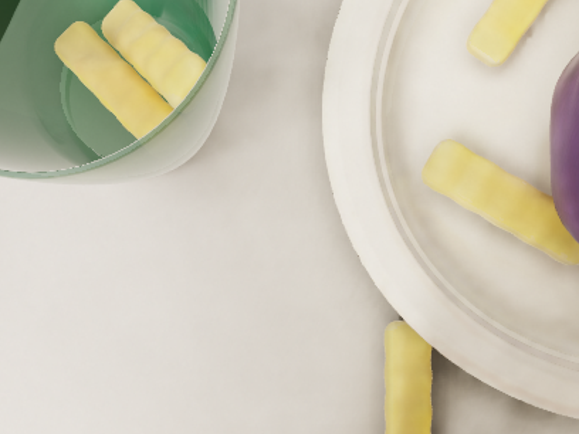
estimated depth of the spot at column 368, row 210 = 179 mm
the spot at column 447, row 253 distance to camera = 192 mm
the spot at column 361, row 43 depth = 185 mm
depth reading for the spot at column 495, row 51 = 190 mm
